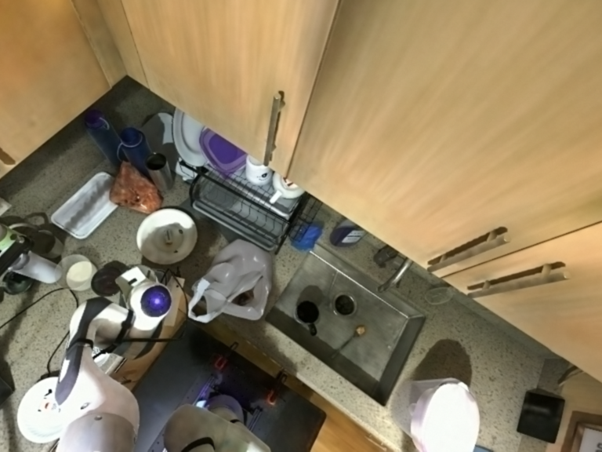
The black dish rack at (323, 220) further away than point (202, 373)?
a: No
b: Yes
b
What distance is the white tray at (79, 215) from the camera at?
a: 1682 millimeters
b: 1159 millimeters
b
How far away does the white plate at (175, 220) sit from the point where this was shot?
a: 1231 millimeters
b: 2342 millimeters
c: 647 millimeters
a
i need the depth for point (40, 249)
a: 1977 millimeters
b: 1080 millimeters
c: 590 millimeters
b
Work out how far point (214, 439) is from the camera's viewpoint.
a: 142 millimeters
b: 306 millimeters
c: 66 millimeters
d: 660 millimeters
d
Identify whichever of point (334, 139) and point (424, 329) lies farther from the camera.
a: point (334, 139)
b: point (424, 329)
b
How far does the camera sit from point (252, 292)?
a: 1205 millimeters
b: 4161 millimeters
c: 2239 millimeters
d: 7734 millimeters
a
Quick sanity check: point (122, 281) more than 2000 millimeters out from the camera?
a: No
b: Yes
a
